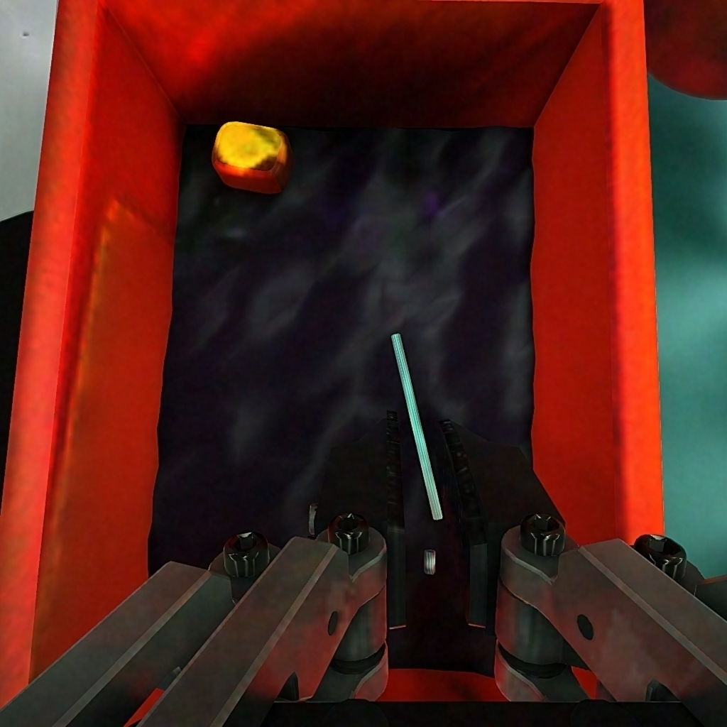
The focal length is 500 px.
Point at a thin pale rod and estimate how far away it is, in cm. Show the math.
Pixel: (431, 481)
Opposite edges: (395, 334), (438, 519)
Apparent span = sqrt((438 - 395)**2 + (519 - 334)**2) = 190 px
Physical span ~ 5.2 cm
Distance = focal length * physical span / apparent span = 500 * 5.2 / 190 = 13.7 cm
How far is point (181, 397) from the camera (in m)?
0.147
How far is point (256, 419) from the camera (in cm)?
14.6
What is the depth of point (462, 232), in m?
0.148
